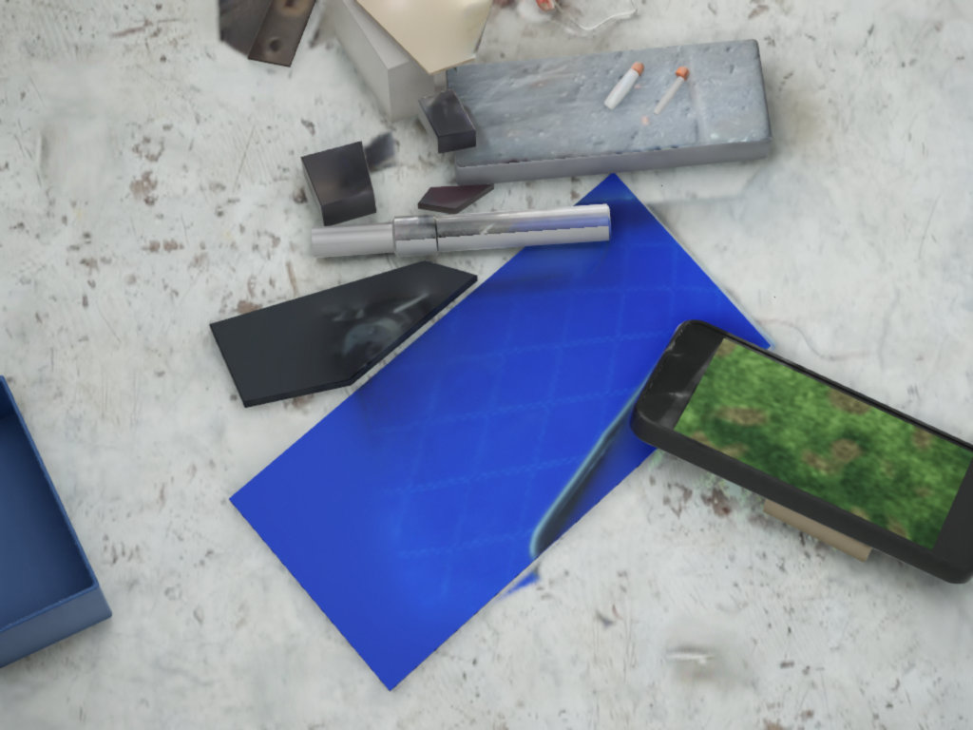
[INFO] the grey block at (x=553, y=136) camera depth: 4.7 feet
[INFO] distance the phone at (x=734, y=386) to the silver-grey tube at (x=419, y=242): 0.5 feet
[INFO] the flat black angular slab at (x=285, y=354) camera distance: 4.7 feet
